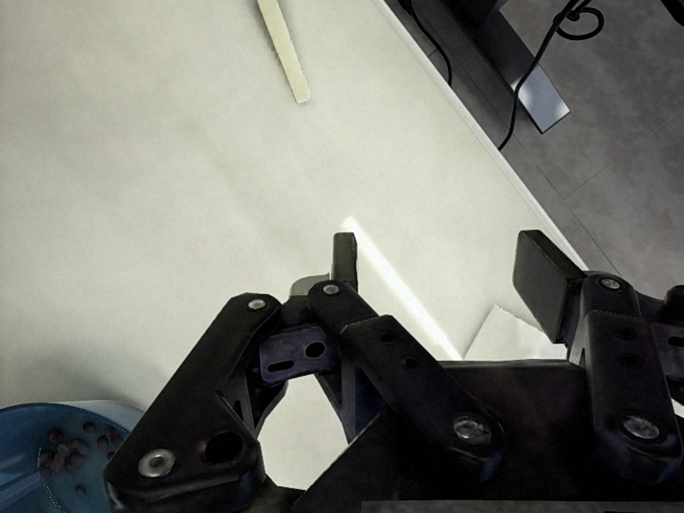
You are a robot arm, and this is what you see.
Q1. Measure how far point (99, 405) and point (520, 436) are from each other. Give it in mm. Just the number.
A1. 317

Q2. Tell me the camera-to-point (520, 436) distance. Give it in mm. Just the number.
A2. 81

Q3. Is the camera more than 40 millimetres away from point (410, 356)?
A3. yep

